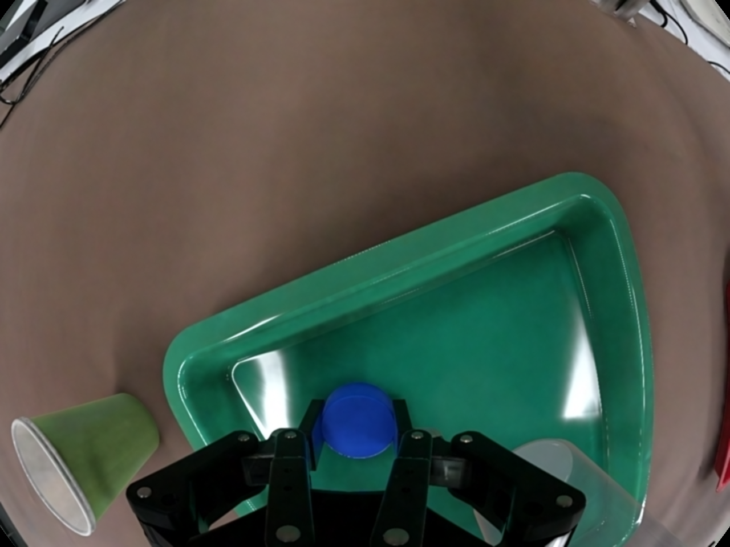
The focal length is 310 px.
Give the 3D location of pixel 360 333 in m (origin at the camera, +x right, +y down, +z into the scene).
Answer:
(-0.002, 0.031, 0.154)

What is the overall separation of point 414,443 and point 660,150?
0.910 feet

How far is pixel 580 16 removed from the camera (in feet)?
0.487

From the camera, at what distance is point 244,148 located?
0.513 ft

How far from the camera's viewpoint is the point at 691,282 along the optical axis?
15.0 centimetres

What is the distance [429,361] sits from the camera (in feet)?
0.501

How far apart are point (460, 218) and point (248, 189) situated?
0.112m

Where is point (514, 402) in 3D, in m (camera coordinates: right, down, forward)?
(0.087, 0.075, 0.152)

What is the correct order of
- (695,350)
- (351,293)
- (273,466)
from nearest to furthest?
(273,466)
(351,293)
(695,350)

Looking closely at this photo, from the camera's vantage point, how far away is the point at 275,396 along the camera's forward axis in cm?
15.5

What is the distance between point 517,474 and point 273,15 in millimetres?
281

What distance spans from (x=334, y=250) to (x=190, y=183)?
98mm

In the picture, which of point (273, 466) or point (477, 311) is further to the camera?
point (477, 311)

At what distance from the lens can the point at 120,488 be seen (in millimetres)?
106

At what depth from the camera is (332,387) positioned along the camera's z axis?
0.154 meters

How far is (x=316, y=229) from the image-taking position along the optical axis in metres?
0.156

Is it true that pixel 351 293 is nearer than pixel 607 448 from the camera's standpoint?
Yes

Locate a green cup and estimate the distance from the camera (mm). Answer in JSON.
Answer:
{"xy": [90, 470], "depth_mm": 88}
